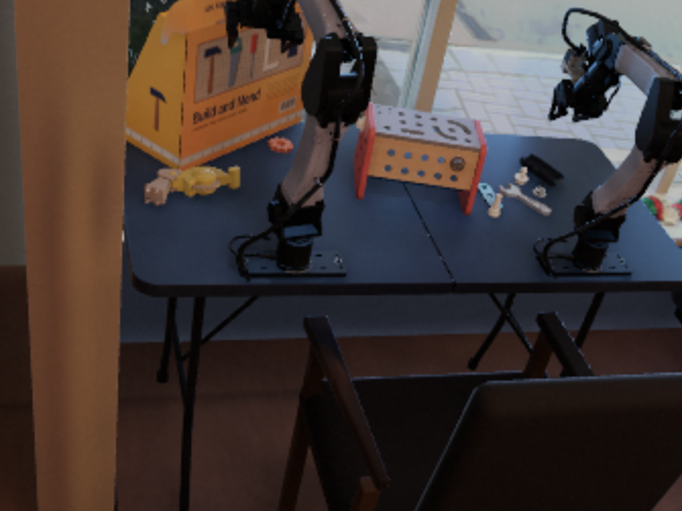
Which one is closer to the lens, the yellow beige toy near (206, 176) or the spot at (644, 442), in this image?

The spot at (644, 442).

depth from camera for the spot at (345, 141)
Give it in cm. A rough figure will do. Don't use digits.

Two hundred eighteen centimetres.

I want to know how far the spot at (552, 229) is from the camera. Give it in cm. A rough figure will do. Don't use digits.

Two hundred four centimetres.

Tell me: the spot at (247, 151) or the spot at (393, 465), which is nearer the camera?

The spot at (393, 465).

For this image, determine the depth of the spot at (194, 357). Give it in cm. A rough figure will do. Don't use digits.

One hundred ninety-three centimetres.

